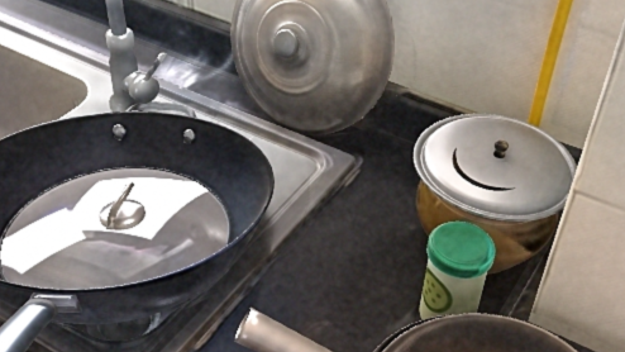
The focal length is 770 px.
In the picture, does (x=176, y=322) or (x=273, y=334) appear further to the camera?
(x=176, y=322)

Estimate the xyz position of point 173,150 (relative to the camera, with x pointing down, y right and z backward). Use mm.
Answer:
(-32, -169, -954)

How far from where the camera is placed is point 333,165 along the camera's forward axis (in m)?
0.937

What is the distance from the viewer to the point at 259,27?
3.090ft

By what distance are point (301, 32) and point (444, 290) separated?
0.361 m

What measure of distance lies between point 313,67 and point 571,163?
1.035 ft

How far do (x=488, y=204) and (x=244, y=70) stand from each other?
39.9 cm

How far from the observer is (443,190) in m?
0.762

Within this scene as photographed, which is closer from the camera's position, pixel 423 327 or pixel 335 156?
pixel 423 327

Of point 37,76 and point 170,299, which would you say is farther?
point 37,76

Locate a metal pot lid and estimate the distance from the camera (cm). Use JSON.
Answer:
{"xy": [306, 23], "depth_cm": 90.7}

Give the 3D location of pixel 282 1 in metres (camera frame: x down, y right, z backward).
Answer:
(-0.208, -0.035, -0.920)

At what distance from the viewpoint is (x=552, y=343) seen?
0.651 m

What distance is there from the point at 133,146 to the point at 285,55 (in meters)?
0.220

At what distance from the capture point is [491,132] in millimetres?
816

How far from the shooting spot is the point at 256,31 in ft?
3.115

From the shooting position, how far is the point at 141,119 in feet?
3.130

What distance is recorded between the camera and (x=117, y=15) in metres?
0.925
